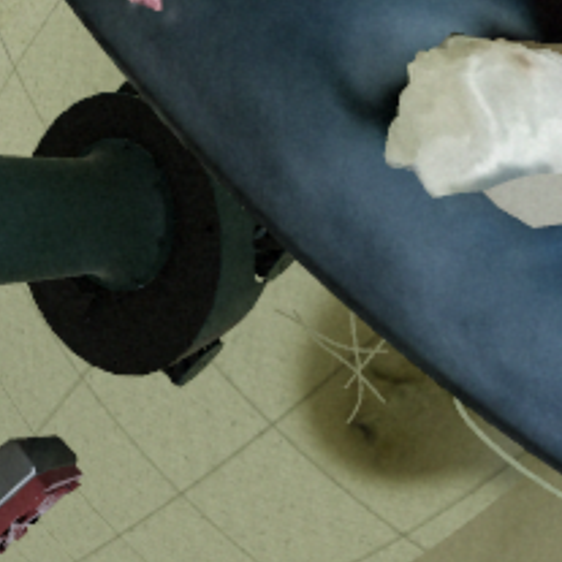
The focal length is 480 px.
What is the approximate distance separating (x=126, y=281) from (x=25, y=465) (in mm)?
746

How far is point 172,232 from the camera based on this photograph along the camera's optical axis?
727 mm

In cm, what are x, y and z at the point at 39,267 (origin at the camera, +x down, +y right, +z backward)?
(0.4, -30.2, -56.0)

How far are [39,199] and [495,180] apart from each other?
0.546 metres

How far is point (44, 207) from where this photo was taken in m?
0.538

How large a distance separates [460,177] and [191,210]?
0.628m

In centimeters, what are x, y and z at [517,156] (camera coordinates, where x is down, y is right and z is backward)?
(-3.1, 6.2, -11.2)

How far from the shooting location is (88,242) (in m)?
0.617

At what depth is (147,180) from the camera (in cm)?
71.2

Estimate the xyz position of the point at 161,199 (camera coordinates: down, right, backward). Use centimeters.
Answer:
(-11.5, -18.3, -71.6)

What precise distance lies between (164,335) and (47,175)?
32.0 cm

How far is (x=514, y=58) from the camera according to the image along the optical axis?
0.104 metres

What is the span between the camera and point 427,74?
0.110 m

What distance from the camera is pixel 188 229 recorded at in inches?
28.43

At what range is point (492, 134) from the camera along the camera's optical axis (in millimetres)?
110

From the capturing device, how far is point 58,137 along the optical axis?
80.2 cm
